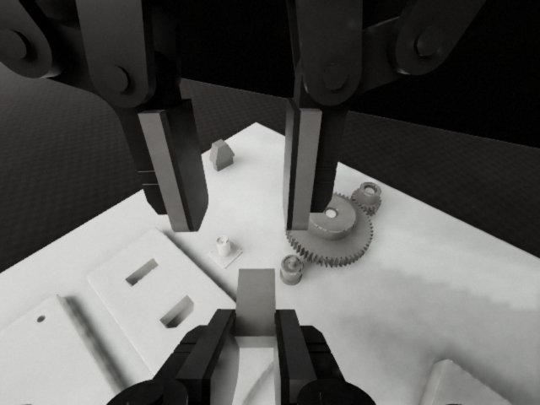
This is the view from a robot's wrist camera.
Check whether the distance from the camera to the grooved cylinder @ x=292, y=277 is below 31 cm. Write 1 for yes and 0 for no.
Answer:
1
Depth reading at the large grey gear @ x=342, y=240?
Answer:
16.5 cm.
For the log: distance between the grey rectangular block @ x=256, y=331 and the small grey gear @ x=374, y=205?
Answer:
14.6 cm.
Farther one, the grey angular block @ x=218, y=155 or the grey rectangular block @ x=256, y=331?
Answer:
The grey angular block.
